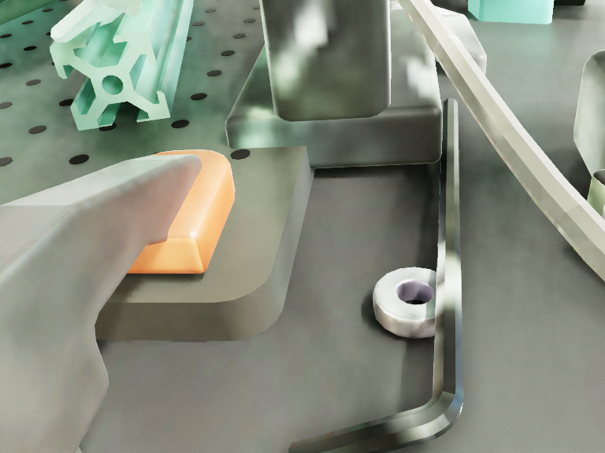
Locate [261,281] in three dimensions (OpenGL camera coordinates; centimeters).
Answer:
(-0.9, -1.2, -13.6)

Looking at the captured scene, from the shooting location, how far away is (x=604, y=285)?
141 millimetres

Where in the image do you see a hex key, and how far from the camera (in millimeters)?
(390, 438), 103 millimeters

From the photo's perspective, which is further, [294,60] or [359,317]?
[294,60]

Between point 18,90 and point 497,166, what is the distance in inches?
7.58

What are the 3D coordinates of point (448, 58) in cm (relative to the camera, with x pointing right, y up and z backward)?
(2.2, 2.6, -9.3)

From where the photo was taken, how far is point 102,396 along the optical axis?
10.3 centimetres

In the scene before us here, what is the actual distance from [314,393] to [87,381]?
4.6cm

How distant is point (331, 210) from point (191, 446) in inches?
3.28

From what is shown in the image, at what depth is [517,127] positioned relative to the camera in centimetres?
7.9

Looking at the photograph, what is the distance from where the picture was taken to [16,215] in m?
0.095

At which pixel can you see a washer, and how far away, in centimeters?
(388, 297), 13.6 centimeters

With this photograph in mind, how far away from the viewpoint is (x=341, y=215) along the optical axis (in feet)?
0.581

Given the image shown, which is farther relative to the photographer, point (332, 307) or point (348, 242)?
point (348, 242)

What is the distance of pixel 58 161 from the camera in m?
0.196

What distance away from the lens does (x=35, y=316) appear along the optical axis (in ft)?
0.282

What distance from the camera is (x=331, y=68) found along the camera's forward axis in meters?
0.172

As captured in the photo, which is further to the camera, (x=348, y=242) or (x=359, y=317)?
(x=348, y=242)

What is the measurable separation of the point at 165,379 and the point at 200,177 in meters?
0.048
